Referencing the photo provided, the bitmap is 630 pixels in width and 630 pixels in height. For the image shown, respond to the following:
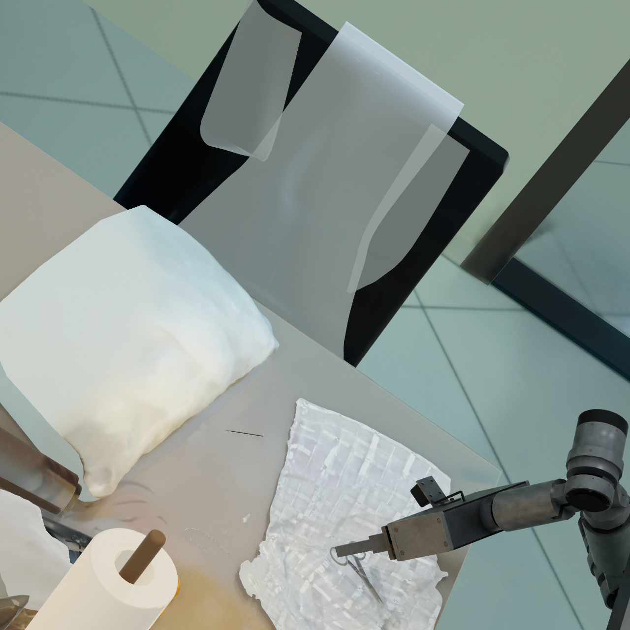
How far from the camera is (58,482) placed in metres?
2.416

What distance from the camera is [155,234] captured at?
274.3cm

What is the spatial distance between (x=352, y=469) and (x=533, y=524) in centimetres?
35.5

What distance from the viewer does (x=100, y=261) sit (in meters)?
2.651

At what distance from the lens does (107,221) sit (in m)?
2.730

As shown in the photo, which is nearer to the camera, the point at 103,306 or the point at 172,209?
the point at 103,306

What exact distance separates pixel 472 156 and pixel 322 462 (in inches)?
18.93

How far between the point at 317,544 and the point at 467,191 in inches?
22.79

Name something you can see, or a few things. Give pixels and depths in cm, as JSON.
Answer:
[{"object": "wooden paper towel holder", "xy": [157, 538], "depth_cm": 212.0}, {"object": "small silver scissors", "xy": [363, 577], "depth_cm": 261.3}, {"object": "white pillow", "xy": [67, 365], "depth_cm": 250.4}]

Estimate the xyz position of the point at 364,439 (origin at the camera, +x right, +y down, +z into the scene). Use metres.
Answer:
(0.060, 0.150, 2.776)

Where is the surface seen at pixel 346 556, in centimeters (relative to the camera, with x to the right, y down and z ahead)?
(3.6, 27.6, 262.0)

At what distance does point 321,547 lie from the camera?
2.611m

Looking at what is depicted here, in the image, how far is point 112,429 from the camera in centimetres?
247.4

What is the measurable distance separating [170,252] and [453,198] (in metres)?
0.442

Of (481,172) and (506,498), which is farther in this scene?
(481,172)

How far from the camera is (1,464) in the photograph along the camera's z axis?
2.395 metres

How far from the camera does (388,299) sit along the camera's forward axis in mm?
3059

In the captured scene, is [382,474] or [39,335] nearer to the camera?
[39,335]
